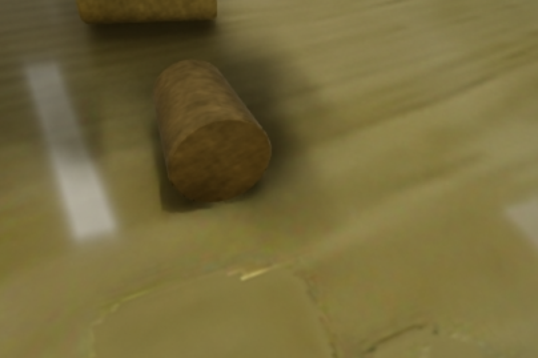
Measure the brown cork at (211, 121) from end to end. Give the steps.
Actual size ≈ 3.4 cm
Edges: (199, 59), (227, 199)
Size in pixels = sqrt((227 - 199)^2 + (199 - 59)^2) = 143 px
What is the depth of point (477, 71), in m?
0.189
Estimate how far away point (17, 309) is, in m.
0.118
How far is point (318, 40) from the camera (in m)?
0.196
